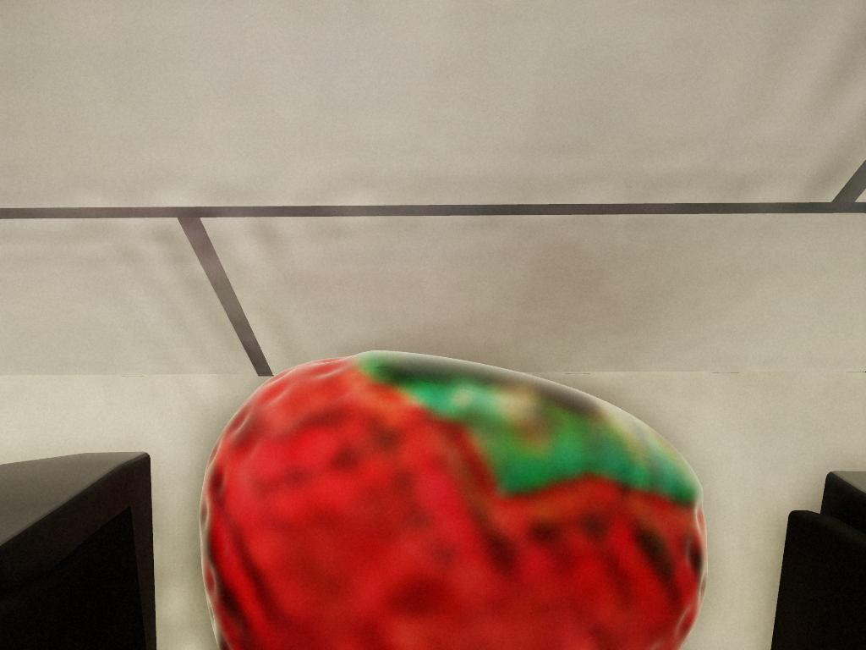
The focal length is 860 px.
[request] What's the horizontal offset of the point at column 161, row 294 from the tool tip in this view? A rough figure will do.
[reply] 0.03 metres left
[request] Robot self-check: advance 0.03 metres in gripper direction; still short of the point at column 161, row 294? Reply YES or NO.
[reply] NO
[request] How far should the end effector advance along its axis to be level with the point at column 260, row 353? A rough figure will do.
[reply] 0.02 metres
[request] remaining gripper advance to the point at column 156, row 326? A rough figure will do.
[reply] 0.02 metres
[request] Estimate the vertical offset, in the gripper's frame, from the end-effector axis to the point at column 161, row 294. A rough figure will do.
[reply] 0.02 metres up
[request] Gripper pointing at the point at column 260, row 353 with under 0.04 metres of offset from its axis? Reply YES or NO.
[reply] YES
